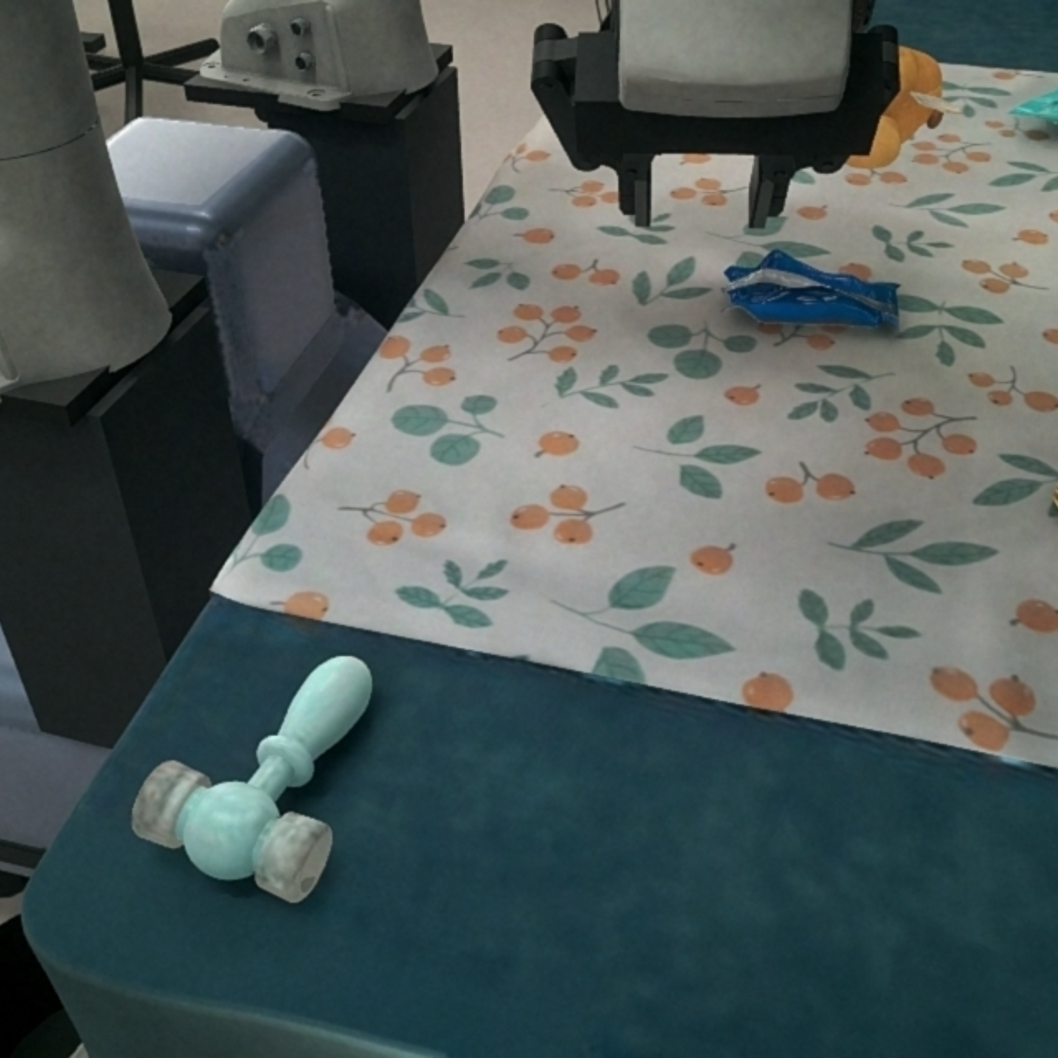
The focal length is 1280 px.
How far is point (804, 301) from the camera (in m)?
0.847
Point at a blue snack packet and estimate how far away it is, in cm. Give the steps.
Position in the image: (820, 291)
Opposite edges: (727, 284), (895, 292)
Apparent size = sqrt((895 - 727)^2 + (292 - 284)^2) = 168 px
Real size ≈ 11.7 cm
Depth = focal length * real size / apparent size = 1280 * 11.7 / 168 = 89.1 cm
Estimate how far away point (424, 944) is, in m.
0.498
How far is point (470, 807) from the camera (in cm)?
55.0
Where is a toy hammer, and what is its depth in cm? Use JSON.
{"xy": [162, 810], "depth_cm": 50.5}
